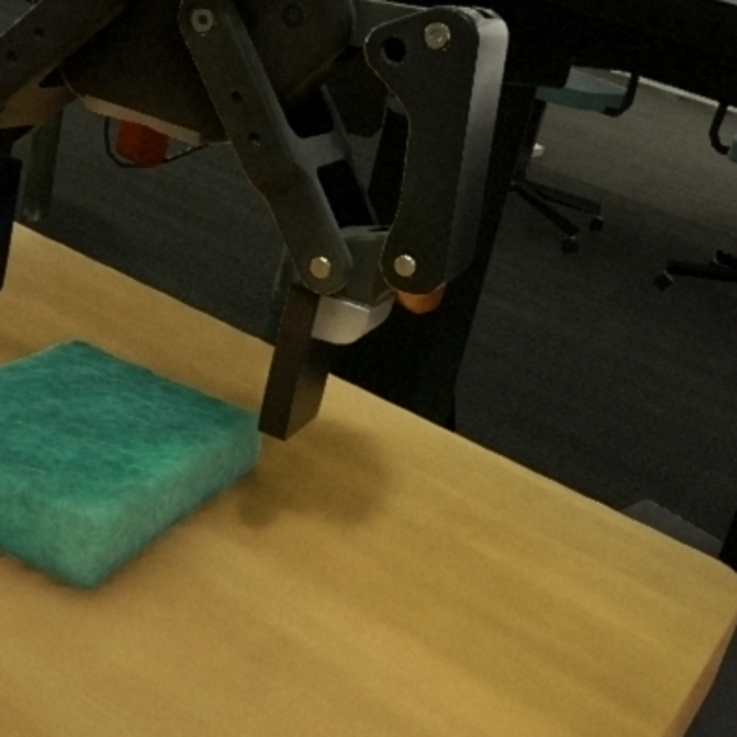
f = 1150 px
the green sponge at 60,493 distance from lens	246 mm
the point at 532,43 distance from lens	599 mm
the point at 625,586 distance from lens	311 mm
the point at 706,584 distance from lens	323 mm
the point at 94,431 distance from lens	276 mm
